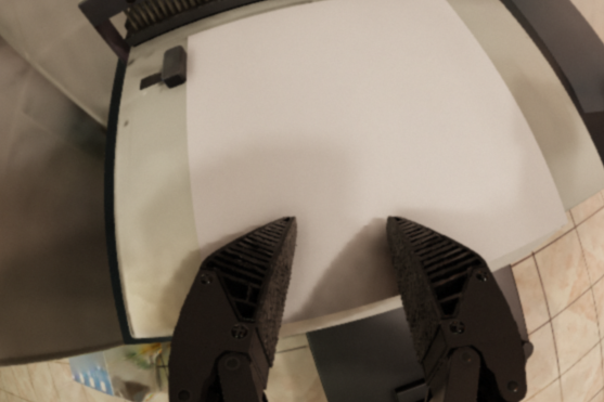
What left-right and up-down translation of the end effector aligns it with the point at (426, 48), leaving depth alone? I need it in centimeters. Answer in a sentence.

6.1 centimeters right and 8.3 centimeters up should do it.

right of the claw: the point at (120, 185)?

no

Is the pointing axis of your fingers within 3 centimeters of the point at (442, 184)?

no

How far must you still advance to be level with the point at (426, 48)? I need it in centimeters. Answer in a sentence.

It's 8.4 centimeters.

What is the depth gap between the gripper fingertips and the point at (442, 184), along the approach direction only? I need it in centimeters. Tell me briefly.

1.4 centimeters more.

